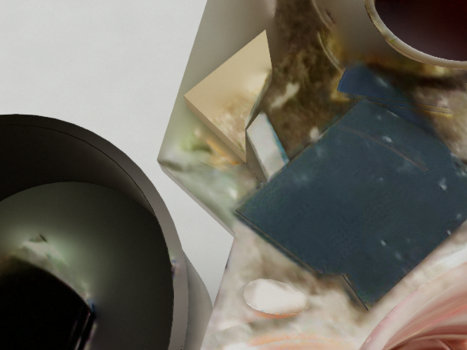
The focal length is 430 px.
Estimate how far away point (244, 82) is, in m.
0.426
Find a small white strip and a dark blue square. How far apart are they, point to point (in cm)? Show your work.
Small white strip: at (270, 163), depth ≈ 41.1 cm
Dark blue square: at (380, 181), depth ≈ 39.8 cm
Gap across the image ≈ 10.0 cm
Depth gap = 41.1 - 39.8 = 1.3 cm
Straight-line distance = √(gap across the image² + depth gap²) = √(10.0² + 1.3²) = 10.1 cm
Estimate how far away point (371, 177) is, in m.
0.400
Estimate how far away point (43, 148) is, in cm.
63.2
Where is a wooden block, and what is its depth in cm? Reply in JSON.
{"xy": [221, 103], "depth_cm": 42.3}
